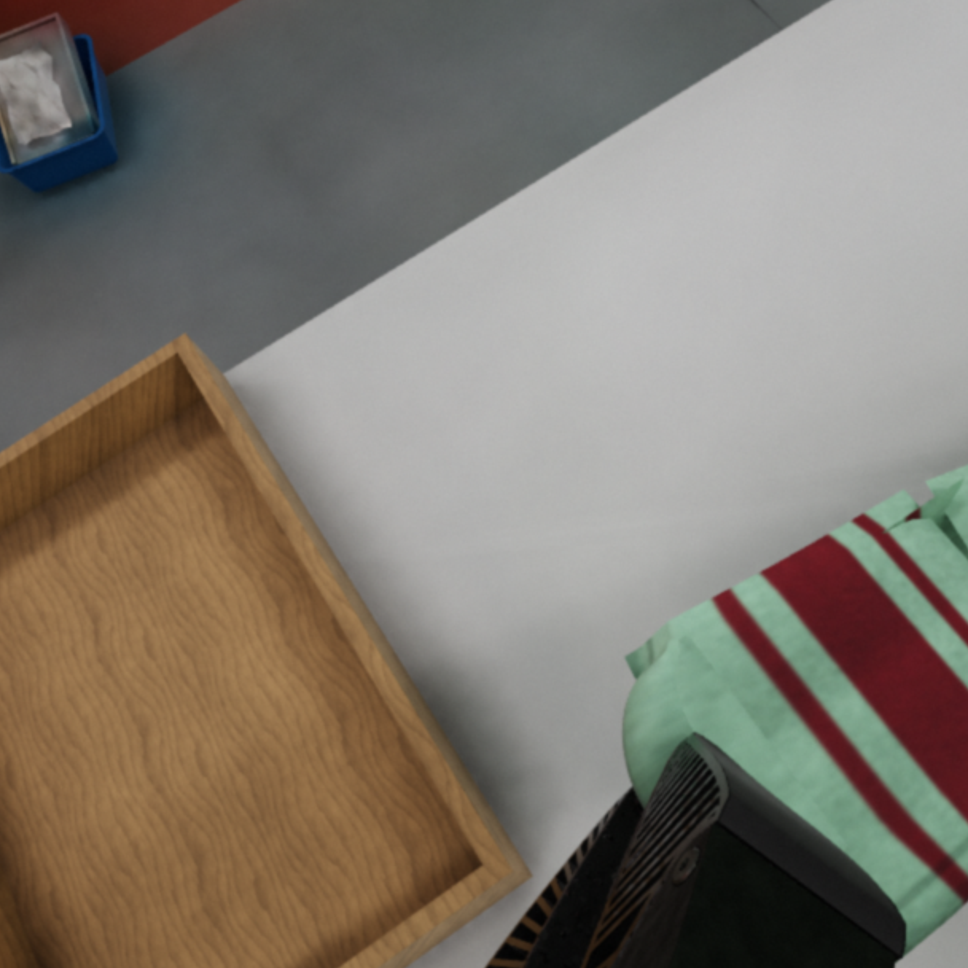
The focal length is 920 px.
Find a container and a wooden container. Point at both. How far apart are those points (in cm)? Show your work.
Container: pixel (39, 124), depth ~ 168.5 cm
Wooden container: pixel (102, 580), depth ~ 44.4 cm
Offset in the image plane ~ 109.4 cm
Depth offset = 168.5 - 44.4 = 124.1 cm
Straight-line distance = sqrt(offset in the image plane**2 + depth offset**2) = sqrt(109.4**2 + 124.1**2) = 165.4 cm
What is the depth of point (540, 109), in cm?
159.0
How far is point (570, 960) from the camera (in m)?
0.14
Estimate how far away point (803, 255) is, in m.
0.45
